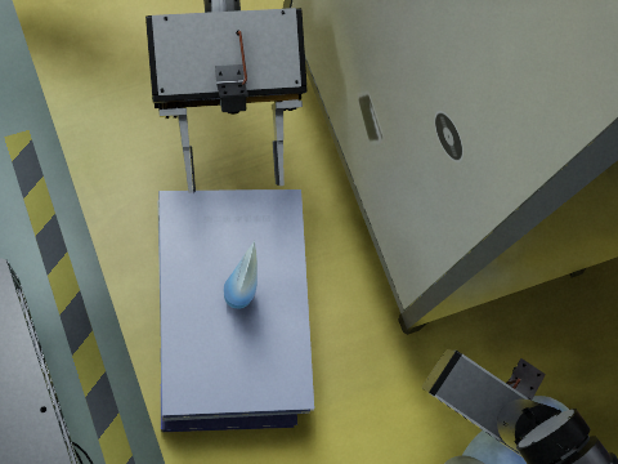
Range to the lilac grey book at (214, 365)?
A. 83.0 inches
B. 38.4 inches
B
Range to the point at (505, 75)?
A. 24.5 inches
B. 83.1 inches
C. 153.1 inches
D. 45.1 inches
A
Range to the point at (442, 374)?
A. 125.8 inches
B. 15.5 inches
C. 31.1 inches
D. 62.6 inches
C
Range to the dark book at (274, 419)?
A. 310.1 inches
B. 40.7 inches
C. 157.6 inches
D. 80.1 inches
B
